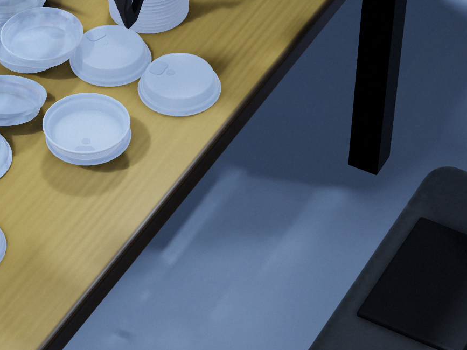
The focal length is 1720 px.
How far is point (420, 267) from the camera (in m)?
2.272
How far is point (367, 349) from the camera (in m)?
2.187
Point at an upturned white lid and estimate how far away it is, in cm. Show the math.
Position in the image: (77, 126)
Edges: (42, 126), (129, 126)
Apparent size = 129 − 42 = 87 px
True size ≈ 8.4 cm
Depth = focal length × true size ÷ apparent size = 1720 × 8.4 ÷ 87 = 166.1 cm
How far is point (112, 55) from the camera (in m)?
1.754
